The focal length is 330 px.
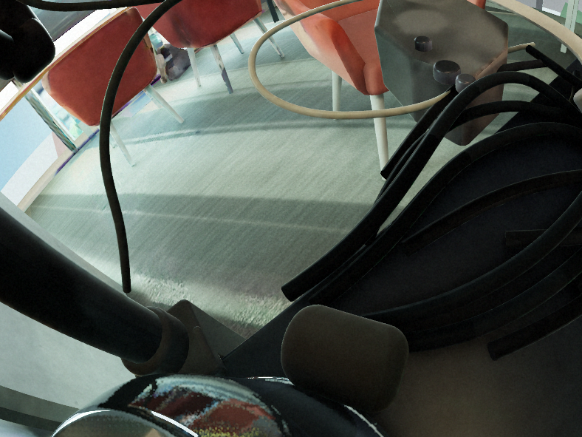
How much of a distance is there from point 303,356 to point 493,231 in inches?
3.10

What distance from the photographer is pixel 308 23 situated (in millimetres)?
812

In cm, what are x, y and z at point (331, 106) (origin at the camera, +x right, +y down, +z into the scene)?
(18.1, -52.2, 146.5)

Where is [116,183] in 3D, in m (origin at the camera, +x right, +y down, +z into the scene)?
(-1.005, -0.216, 1.704)

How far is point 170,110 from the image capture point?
1750mm

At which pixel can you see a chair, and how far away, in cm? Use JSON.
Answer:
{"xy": [218, 15], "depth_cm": 147.2}

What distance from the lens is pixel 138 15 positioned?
1273 millimetres

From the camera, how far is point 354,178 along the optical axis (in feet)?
3.811

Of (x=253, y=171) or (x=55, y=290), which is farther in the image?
(x=253, y=171)

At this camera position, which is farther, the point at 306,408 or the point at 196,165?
the point at 196,165

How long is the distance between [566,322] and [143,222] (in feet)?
5.023

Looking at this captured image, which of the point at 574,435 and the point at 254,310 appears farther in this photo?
the point at 254,310

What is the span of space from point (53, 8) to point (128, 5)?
3.5 centimetres

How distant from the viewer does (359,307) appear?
0.101 m

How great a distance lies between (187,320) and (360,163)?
1152 millimetres

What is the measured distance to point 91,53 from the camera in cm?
120.2

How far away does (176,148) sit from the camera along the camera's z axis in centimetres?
167.4

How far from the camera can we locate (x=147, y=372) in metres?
0.090
